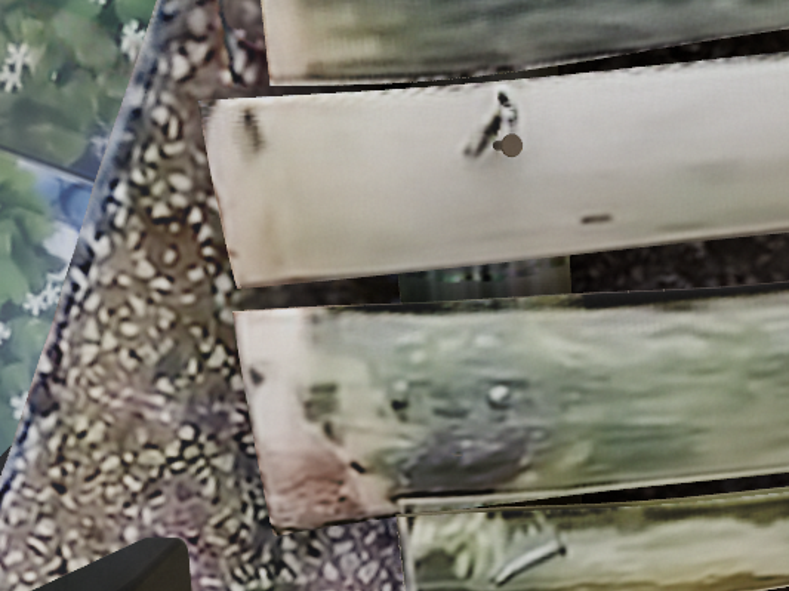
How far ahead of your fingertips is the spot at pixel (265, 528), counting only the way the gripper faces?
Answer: 10.7cm
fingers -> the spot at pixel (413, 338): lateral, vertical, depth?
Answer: left by 2.7cm, up by 0.0cm, forward by 9.0cm
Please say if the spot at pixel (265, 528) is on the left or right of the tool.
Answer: left
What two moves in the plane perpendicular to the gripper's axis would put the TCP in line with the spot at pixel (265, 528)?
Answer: left by 6.2cm, down by 4.8cm
